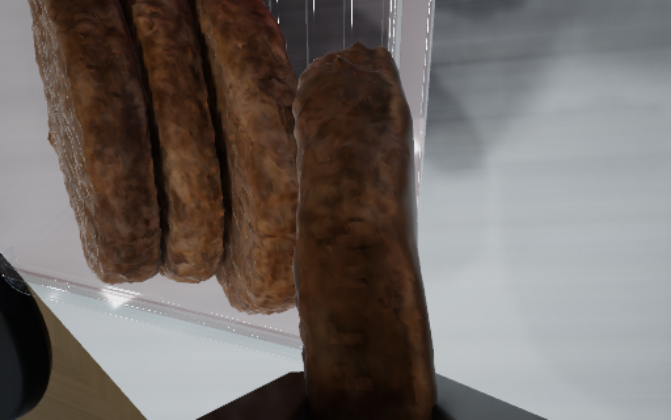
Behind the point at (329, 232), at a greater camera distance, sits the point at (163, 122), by 86 millimeters.
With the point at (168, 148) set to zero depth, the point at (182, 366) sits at 139 millimeters.
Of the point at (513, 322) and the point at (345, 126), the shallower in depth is the point at (345, 126).
